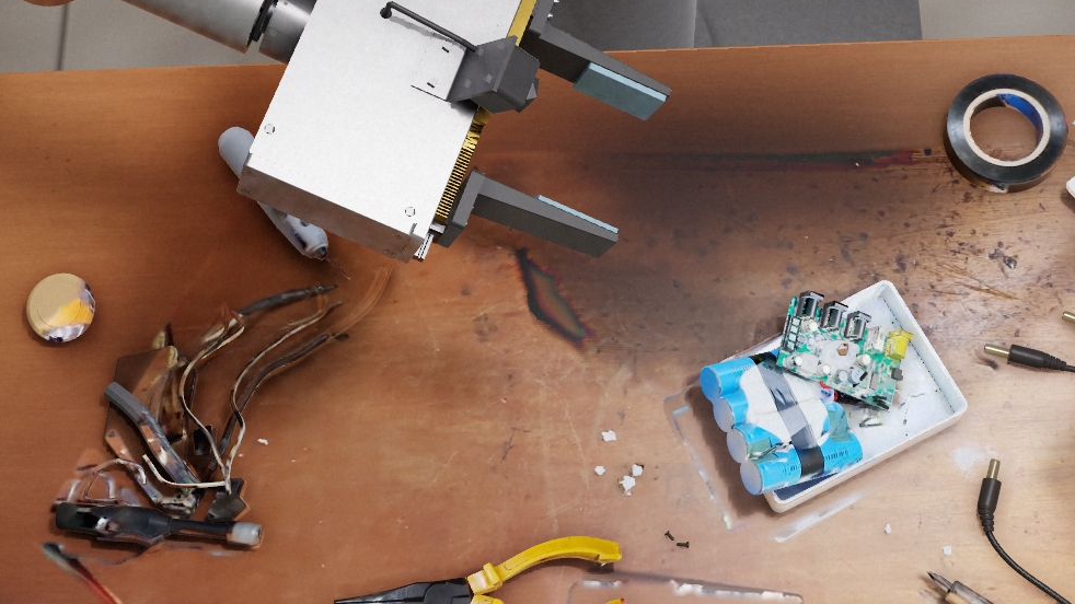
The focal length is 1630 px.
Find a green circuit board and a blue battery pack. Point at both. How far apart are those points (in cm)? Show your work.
Green circuit board: pixel (869, 379), depth ≈ 89.2 cm
Blue battery pack: pixel (789, 443), depth ≈ 85.7 cm
Offset across the image ≈ 5.9 cm
Depth offset = 89.2 - 85.7 = 3.5 cm
Total distance = sqrt(offset across the image^2 + depth offset^2) = sqrt(5.9^2 + 3.5^2) = 6.9 cm
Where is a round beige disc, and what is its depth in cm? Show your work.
Pixel: (69, 300)
Edges: (26, 308), (95, 308)
Size in pixels = 95 - 26 = 69 px
Real size ≈ 4.0 cm
Distance = focal length * real size / size in pixels = 1630 * 4.0 / 69 = 94.5 cm
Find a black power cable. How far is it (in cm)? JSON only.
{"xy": [1044, 359], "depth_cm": 89.0}
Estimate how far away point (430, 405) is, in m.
0.919
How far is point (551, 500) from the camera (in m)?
0.894
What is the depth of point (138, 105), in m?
1.004
